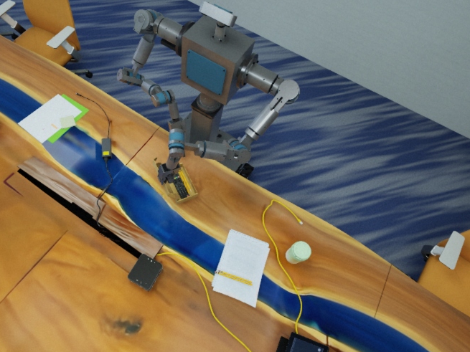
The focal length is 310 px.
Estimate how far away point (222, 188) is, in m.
1.76
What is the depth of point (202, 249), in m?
1.59
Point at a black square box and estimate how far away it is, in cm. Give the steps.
Pixel: (142, 277)
Edge pixels: (134, 265), (156, 278)
Size in the image = sqrt((156 - 134)**2 + (278 - 265)**2) = 26 px
True size ~ 12.1 cm
Depth = focal length * true size / size in the image = 310 * 12.1 / 26 = 144.3 cm
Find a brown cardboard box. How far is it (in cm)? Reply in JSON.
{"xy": [171, 192], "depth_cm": 163.4}
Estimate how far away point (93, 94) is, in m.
1.98
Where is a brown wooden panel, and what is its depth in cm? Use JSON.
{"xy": [47, 173], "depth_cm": 169.5}
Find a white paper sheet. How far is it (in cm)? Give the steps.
Pixel: (37, 125)
Edge pixels: (30, 133), (69, 102)
Size in the image = sqrt((69 - 30)**2 + (133 - 102)**2) = 50 px
True size ~ 29.4 cm
Depth = focal length * true size / size in the image = 310 * 29.4 / 50 = 182.3 cm
